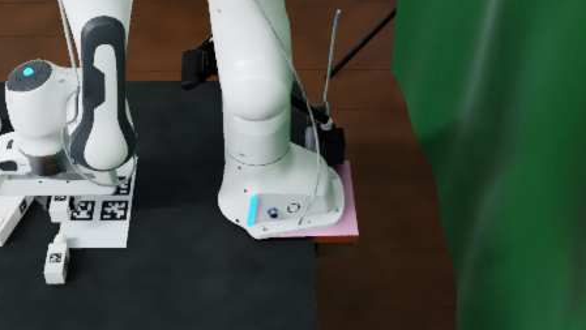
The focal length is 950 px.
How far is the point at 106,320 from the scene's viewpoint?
1513mm

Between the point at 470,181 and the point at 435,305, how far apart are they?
371 mm

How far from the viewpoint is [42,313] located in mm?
1519

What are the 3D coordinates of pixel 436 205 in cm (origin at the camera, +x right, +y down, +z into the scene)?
(40.5, 11.4, 268.8)

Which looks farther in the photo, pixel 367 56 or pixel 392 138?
pixel 367 56

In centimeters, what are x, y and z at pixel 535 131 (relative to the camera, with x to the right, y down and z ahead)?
(42.4, -6.0, 166.7)

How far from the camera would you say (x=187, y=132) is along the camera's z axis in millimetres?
1820

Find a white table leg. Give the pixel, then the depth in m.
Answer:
[59, 270], 1.543 m

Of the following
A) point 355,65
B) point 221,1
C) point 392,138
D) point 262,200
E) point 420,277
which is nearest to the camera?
point 221,1

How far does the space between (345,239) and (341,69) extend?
1527mm

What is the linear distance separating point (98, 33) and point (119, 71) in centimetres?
6.6

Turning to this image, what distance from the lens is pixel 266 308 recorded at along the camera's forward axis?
1535 mm

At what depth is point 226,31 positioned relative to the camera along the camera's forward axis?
1.347m

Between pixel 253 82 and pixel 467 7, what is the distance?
1100 millimetres

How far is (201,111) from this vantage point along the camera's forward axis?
1.863 meters

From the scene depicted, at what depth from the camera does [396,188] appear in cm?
273.2

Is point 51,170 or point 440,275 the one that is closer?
point 51,170

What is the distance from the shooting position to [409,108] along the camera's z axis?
9.629 feet
